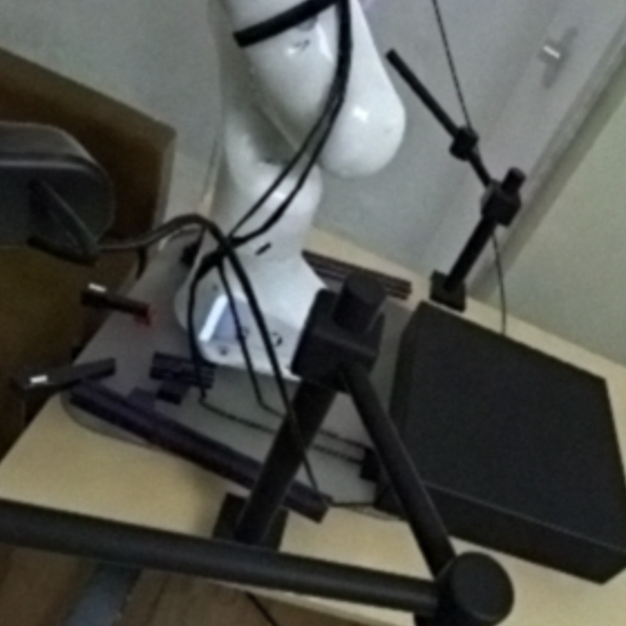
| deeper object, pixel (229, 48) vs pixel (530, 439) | pixel (530, 439) |
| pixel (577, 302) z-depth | 154.3 cm |
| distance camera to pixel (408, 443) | 71.4 cm |
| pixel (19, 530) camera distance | 26.3 cm |
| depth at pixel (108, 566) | 123.7 cm |
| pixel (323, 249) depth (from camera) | 111.6 cm |
